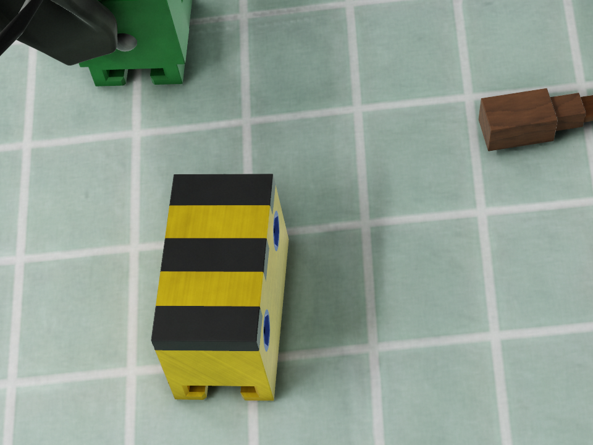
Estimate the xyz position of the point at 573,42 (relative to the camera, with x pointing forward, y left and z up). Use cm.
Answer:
(60.2, -9.8, 6.3)

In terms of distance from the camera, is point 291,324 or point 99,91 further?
point 99,91

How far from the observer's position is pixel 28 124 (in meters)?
0.612

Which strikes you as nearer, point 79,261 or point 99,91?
point 79,261

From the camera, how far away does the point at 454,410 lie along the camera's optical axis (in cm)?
53.1

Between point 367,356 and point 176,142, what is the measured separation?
11.0 cm

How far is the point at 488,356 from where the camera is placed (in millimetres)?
540

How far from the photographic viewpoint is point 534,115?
57.1cm

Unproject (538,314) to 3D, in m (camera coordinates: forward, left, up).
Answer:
(0.546, -0.077, -0.029)

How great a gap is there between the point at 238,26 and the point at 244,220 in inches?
4.60

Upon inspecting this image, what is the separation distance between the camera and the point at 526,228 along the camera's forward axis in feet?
1.849

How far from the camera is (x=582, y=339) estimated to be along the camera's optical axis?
53.9 cm

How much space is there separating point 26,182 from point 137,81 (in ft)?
0.181

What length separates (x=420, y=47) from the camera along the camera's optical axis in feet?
1.995

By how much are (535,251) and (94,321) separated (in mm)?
147

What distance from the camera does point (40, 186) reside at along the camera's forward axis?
0.597 metres
